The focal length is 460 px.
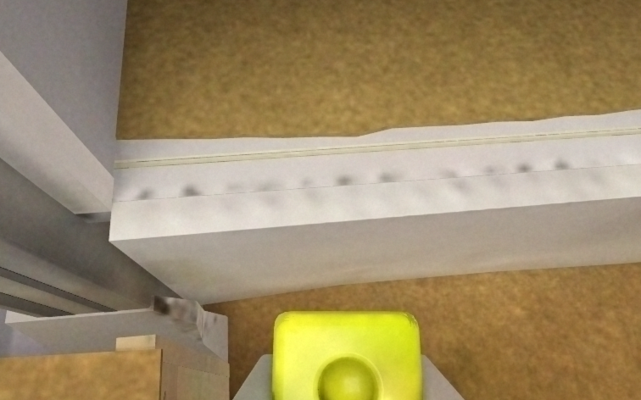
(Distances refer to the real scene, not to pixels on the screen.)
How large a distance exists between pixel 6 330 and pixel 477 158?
2.203ft

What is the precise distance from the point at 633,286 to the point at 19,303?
1.767ft

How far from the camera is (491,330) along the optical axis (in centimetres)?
45.0

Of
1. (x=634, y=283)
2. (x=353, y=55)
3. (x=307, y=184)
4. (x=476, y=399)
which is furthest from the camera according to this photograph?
(x=634, y=283)

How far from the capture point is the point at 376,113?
0.828ft

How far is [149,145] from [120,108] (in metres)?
0.03

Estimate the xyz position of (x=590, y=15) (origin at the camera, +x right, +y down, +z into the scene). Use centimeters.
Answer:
(16.9, -11.6, 28.6)

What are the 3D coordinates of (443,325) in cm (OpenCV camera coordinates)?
(12.1, 12.4, 45.2)

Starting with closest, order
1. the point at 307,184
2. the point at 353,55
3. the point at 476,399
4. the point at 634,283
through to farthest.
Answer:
the point at 307,184 < the point at 353,55 < the point at 476,399 < the point at 634,283

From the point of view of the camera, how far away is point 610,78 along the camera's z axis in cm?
26.8

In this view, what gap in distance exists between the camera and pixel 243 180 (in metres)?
0.24

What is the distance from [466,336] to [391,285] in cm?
8.7

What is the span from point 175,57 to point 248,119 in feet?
0.20

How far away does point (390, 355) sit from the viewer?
0.343 ft

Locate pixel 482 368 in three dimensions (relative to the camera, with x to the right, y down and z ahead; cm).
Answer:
(15.4, 16.1, 43.7)

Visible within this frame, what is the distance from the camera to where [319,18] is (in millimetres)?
278

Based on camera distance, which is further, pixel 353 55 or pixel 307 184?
pixel 353 55

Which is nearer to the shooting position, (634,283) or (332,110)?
(332,110)

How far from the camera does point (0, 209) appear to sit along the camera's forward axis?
0.17m

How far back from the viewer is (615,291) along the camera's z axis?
18.39 inches

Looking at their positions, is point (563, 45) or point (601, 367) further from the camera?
point (601, 367)

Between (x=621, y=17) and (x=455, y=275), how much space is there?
271 millimetres

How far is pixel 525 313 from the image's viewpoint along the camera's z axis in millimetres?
457
